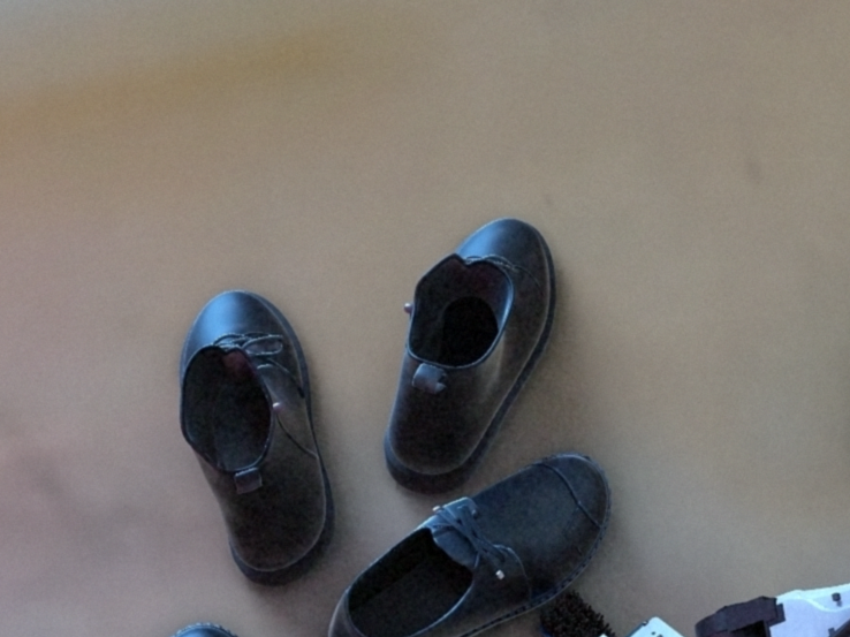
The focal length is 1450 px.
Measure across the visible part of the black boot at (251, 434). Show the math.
Actual size ≈ 24.6 cm
Edges: (223, 293), (282, 586)
Apparent size = √((282 − 223)² + (586 − 293)²) = 299 px
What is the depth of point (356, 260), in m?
1.24
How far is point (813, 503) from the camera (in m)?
1.14
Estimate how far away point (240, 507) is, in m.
1.03
